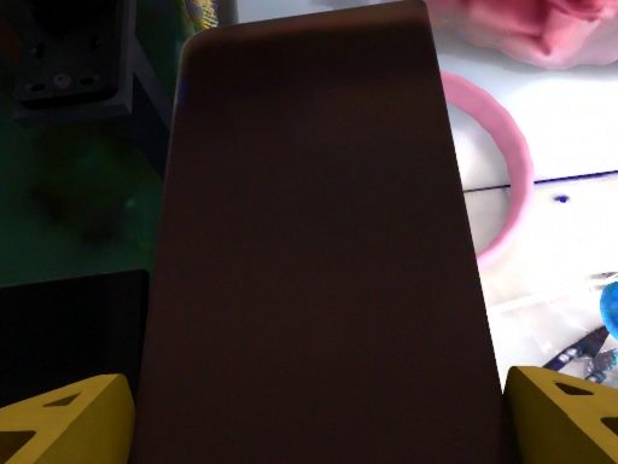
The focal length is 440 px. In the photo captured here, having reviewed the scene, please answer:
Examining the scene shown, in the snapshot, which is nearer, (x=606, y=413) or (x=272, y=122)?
(x=606, y=413)

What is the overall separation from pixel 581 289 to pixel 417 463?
21.5 cm

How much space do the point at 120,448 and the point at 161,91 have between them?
1.458 feet

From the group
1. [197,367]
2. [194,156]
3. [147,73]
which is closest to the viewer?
[197,367]

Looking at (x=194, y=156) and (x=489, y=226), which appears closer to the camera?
(x=194, y=156)

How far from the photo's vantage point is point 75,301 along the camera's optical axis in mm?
585

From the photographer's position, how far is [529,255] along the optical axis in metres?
0.27

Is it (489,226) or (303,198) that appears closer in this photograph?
(303,198)

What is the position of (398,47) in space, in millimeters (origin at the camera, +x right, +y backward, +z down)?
(27, -133, -55)

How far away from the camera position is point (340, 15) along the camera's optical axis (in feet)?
0.46

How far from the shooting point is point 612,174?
0.933 ft

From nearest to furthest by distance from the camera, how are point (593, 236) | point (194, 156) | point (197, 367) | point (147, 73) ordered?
point (197, 367) → point (194, 156) → point (593, 236) → point (147, 73)

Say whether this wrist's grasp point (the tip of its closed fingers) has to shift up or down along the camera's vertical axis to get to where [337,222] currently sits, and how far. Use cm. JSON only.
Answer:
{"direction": "up", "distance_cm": 3.4}

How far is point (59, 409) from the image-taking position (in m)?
0.07

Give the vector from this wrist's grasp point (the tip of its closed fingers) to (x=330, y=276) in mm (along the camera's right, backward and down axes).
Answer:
(3, -9, -22)

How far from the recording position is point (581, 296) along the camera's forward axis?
0.26 meters

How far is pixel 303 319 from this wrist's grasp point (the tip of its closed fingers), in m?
0.01

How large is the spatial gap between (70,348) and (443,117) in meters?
0.58

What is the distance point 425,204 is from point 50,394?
89 mm

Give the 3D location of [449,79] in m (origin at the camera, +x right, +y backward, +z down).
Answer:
(0.093, -0.292, -0.101)

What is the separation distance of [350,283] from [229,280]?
0.092ft

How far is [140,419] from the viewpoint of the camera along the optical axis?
0.298ft

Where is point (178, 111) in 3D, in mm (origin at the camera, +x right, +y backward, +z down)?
(-37, -126, -34)

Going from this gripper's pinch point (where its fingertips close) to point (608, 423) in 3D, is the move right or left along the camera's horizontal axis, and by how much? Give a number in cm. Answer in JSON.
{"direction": "right", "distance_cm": 4.6}

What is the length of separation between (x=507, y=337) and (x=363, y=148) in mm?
182

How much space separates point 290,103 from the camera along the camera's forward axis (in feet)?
0.41

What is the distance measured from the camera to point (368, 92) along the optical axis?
0.414 feet
